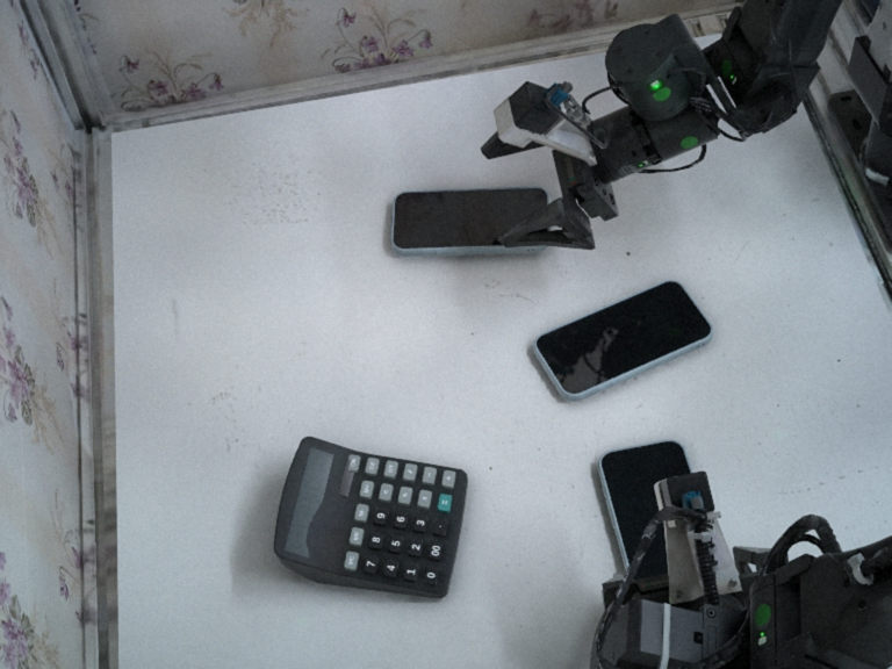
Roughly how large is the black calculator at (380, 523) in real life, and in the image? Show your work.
Physical size ≈ 14.8 cm
Edges: (280, 502), (459, 541)
Size in pixels = √((459 − 280)² + (541 − 502)²) = 183 px
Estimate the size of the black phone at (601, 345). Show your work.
Physical size ≈ 14.4 cm
Edges: (550, 368), (695, 305)
Size in pixels = √((695 − 550)² + (368 − 305)²) = 158 px
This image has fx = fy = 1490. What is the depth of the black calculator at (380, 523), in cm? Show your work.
Depth = focal length × physical size / size in pixels = 1490 × 14.8 / 183 = 120.5 cm
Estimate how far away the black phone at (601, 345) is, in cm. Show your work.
Depth = focal length × physical size / size in pixels = 1490 × 14.4 / 158 = 135.8 cm
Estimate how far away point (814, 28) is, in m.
1.187
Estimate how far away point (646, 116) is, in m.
1.227
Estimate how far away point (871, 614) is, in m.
0.841
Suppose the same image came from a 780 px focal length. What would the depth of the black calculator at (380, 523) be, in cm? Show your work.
Depth = focal length × physical size / size in pixels = 780 × 14.8 / 183 = 63.1 cm
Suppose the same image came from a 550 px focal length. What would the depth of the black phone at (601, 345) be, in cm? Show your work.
Depth = focal length × physical size / size in pixels = 550 × 14.4 / 158 = 50.1 cm
